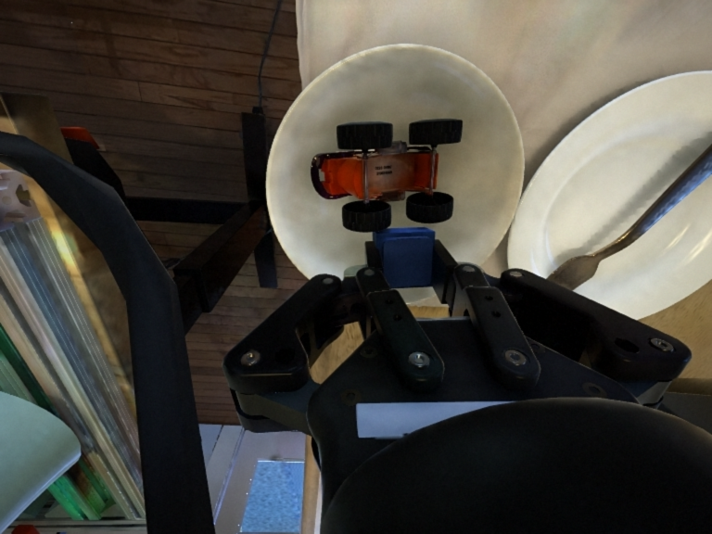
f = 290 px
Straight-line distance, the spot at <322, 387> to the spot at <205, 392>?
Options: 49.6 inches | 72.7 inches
72.7 inches

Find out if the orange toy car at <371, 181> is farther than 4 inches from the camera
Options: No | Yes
Yes

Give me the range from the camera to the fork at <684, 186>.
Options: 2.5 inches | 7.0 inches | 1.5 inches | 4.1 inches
7.0 inches

